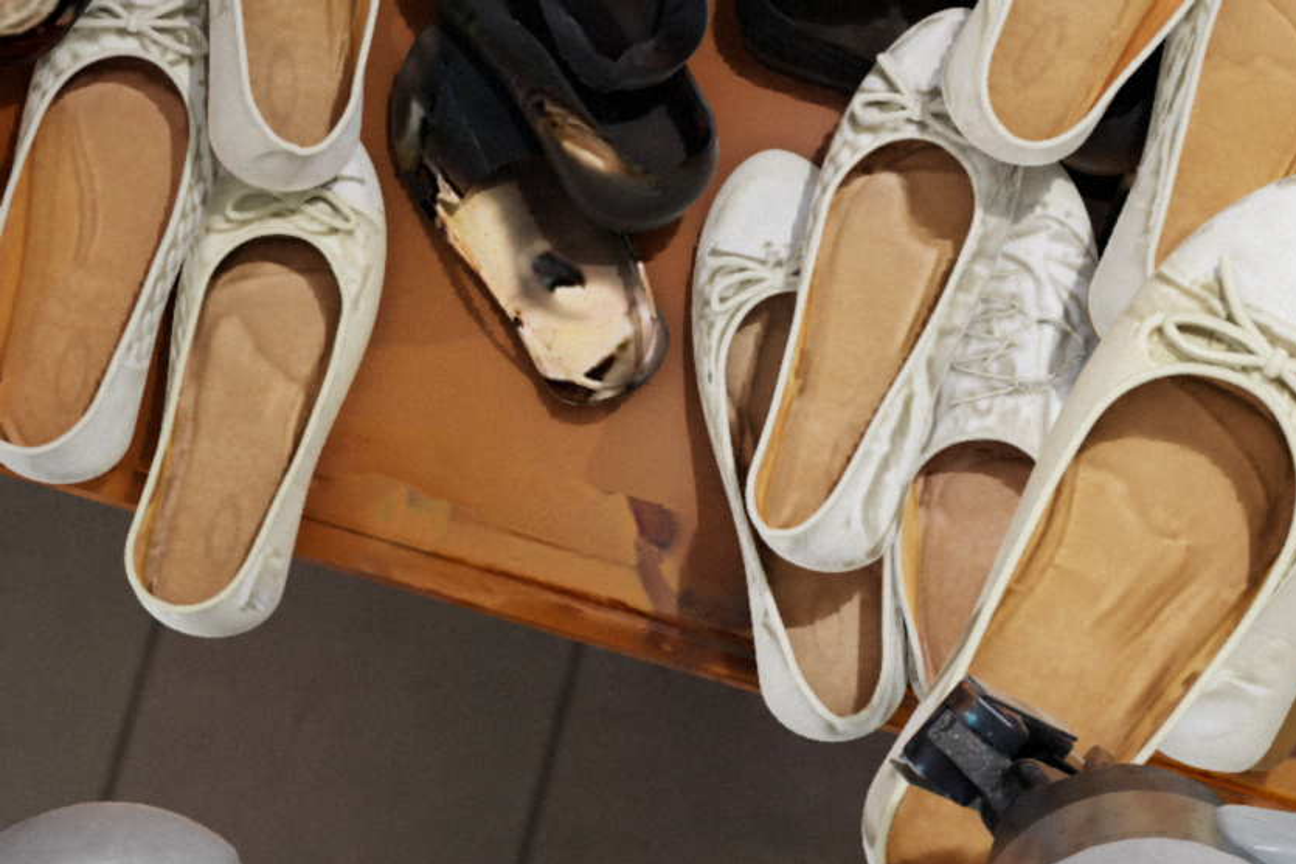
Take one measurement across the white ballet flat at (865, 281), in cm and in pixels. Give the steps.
Physical size ≈ 7.2 cm
Opposite edges: (802, 260), (971, 316)
Size in the image = √((971 - 802)² + (316 - 260)²) = 178 px
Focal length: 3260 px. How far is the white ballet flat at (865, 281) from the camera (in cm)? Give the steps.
Depth = focal length · physical size / size in the image = 3260 · 7.2 / 178 = 131.9 cm
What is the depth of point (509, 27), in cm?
134.3
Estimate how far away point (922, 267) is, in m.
1.34
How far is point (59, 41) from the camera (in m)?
1.35
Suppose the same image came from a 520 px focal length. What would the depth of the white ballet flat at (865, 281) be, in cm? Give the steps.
Depth = focal length · physical size / size in the image = 520 · 7.2 / 178 = 21.0 cm
